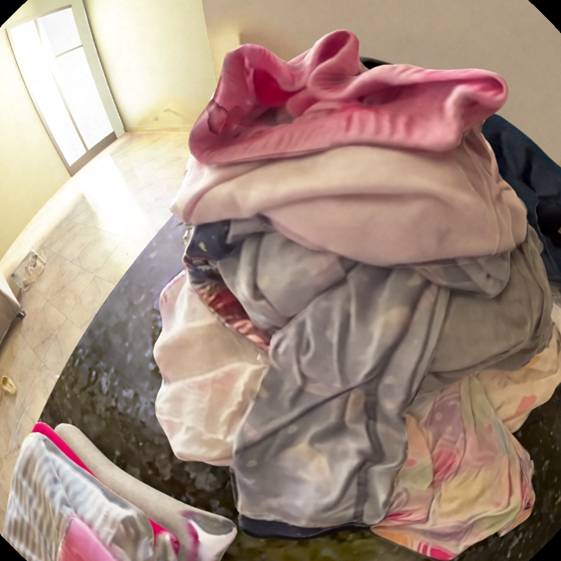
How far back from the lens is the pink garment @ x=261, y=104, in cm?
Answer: Roughly 17.1 cm.
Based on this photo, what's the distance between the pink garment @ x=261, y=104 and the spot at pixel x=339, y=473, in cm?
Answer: roughly 26.9 cm
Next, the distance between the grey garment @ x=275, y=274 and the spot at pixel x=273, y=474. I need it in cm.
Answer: 14.0 cm or so.
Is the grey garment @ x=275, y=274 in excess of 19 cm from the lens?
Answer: no
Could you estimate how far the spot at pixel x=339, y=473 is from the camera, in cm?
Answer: Looks like 13.0 cm.
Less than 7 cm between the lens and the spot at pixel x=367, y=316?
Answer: no
